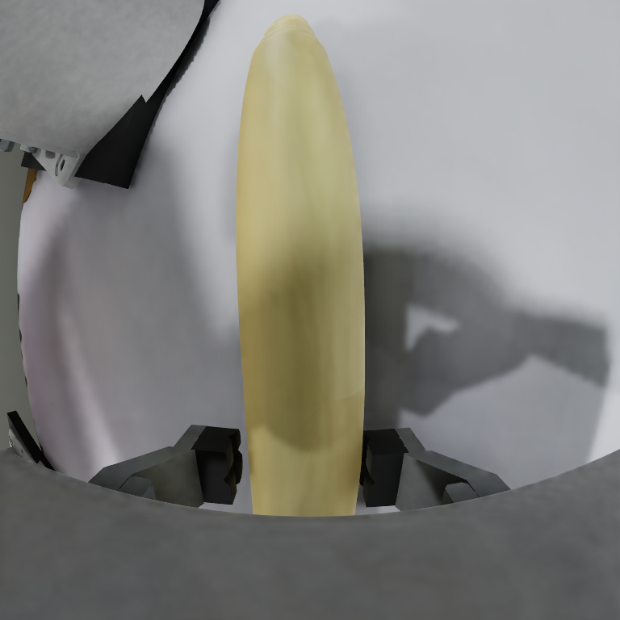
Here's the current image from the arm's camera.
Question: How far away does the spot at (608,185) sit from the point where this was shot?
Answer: 0.069 m

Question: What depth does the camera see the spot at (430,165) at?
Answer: 0.093 m

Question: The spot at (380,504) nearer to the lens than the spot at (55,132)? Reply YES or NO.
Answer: YES

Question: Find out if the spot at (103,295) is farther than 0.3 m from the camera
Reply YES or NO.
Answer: NO

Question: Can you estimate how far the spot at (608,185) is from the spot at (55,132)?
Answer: 0.252 m

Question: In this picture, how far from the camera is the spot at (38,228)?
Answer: 0.193 m

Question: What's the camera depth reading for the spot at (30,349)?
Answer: 0.212 m

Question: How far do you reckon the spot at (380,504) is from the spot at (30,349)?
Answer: 0.320 m

